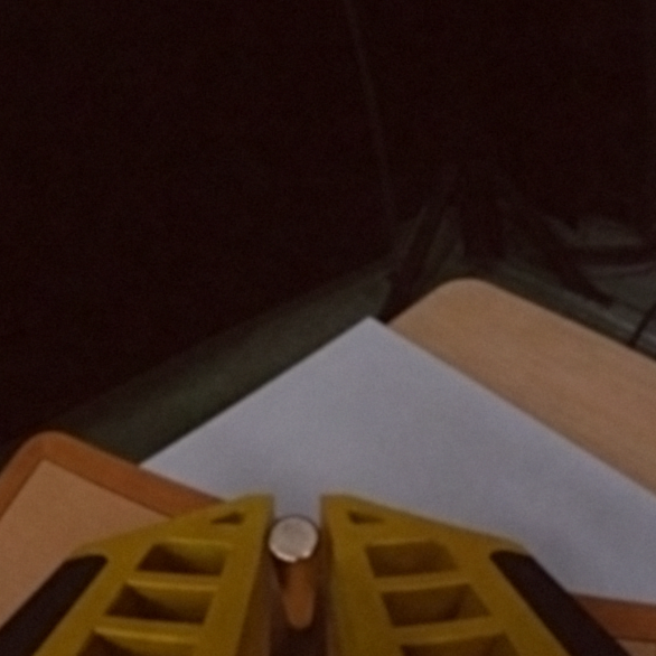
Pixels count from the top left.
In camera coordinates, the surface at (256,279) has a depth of 44.6 inches.
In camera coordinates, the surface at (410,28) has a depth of 41.5 inches.
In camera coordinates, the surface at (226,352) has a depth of 51.9 inches.
